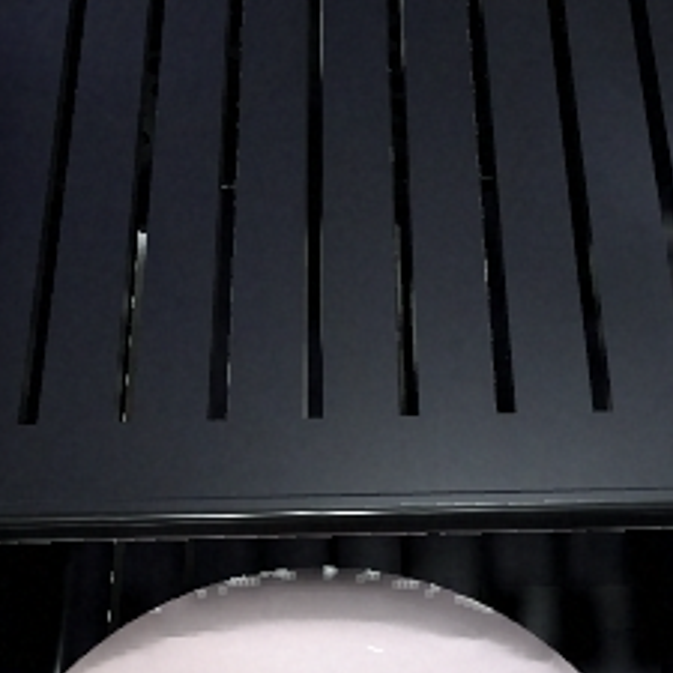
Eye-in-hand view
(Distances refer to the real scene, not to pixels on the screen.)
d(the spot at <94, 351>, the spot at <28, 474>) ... 0.016 meters
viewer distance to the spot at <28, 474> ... 0.161 meters
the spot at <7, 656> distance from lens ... 0.207 meters
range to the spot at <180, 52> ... 0.197 meters
